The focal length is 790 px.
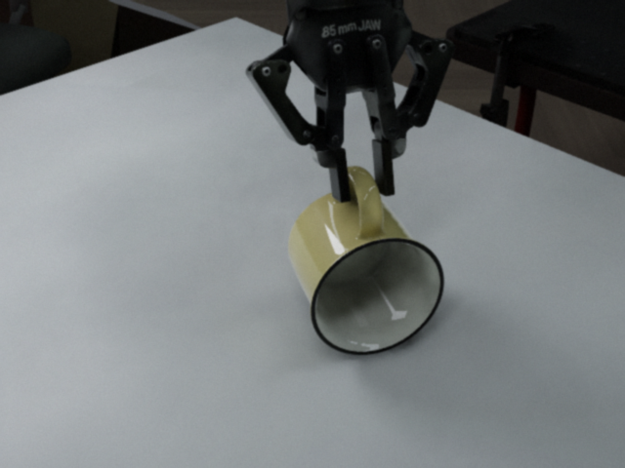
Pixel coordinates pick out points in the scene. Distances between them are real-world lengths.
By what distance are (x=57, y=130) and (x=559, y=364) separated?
0.566m

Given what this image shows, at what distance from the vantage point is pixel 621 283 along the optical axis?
62.3 centimetres

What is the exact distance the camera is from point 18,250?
26.39 inches

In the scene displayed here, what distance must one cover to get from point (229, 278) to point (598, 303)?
28.7 centimetres

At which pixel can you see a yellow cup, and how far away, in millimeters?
(395, 277), 599 millimeters

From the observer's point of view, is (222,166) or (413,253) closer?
(413,253)

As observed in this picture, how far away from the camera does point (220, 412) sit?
0.522m

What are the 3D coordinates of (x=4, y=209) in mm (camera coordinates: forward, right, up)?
(721, -281, 23)

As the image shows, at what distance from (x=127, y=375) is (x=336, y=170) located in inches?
8.03

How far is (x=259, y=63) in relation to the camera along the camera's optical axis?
48.8 centimetres

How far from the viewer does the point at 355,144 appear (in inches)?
31.73

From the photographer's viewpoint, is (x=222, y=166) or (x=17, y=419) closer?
(x=17, y=419)

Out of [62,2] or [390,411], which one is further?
[62,2]

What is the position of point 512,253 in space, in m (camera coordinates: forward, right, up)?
(0.656, 0.166, -0.016)

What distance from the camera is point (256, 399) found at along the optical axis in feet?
1.742

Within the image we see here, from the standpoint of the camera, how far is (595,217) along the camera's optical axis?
695 millimetres

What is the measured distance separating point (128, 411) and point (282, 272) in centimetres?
17.5

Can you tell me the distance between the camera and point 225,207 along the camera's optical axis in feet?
2.355
